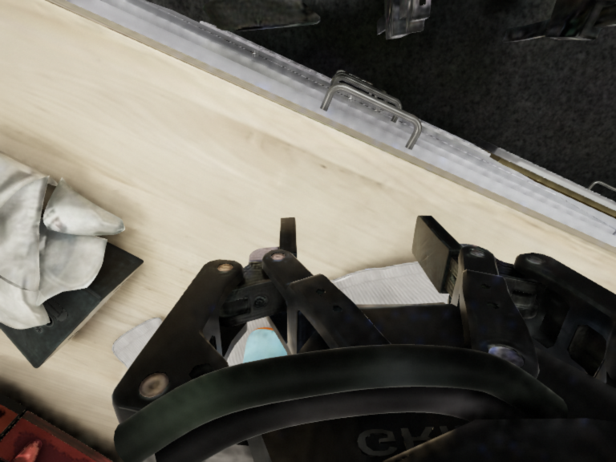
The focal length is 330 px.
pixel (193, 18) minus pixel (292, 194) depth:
0.698 m
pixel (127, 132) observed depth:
0.253 m
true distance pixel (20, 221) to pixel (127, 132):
0.102 m
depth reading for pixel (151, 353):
0.076 m
